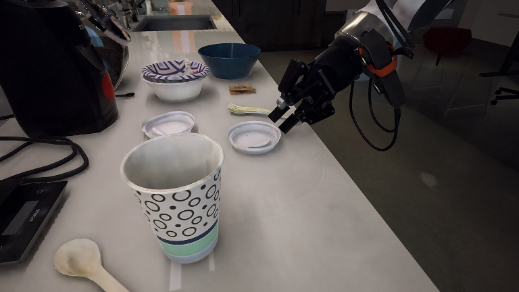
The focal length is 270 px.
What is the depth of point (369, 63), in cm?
38.6
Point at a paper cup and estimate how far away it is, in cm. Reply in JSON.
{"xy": [169, 196], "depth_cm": 21.2}
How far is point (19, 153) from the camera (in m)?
0.443
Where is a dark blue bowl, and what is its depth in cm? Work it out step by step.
Position in the image: (222, 61)
Opposite edges: (203, 61), (256, 61)
Size in pixels = 256 - 203 = 53 px
Actual size ~ 14.3 cm
Depth = focal length * actual size / size in pixels = 270 * 14.3 / 53 = 72.8 cm
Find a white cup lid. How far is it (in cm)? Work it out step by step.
Position in the image: (267, 136)
Opposite edges: (227, 137), (280, 137)
Size in pixels = 280 - 227 = 53 px
Actual size ~ 9.1 cm
Depth = focal length * actual size / size in pixels = 270 * 9.1 / 53 = 46.4 cm
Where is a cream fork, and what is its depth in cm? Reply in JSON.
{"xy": [240, 108], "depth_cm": 57.9}
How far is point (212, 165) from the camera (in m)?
0.279
